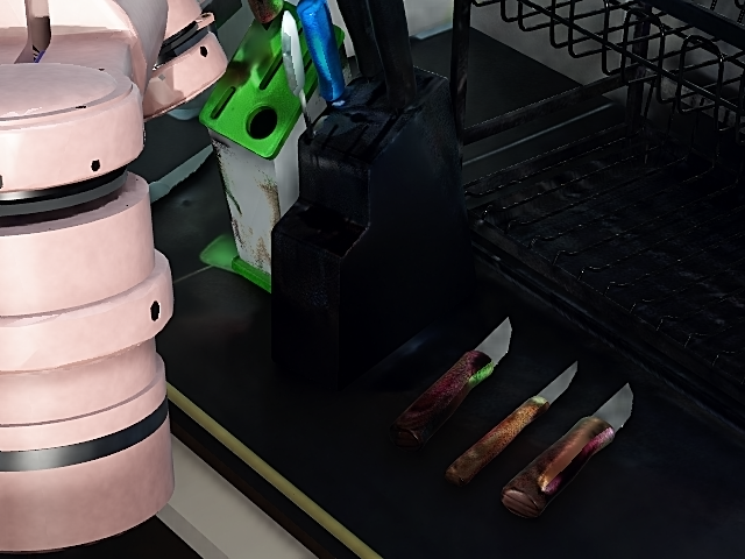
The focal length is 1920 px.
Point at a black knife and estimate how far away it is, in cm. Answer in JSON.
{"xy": [397, 32], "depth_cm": 124.9}
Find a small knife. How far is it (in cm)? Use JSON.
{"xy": [589, 433], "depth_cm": 128.4}
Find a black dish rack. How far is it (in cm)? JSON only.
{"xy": [659, 79], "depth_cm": 129.2}
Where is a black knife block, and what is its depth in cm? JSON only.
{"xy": [331, 317], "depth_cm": 131.6}
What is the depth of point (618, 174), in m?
1.61
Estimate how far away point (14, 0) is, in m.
0.68
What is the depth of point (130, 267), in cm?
60.5
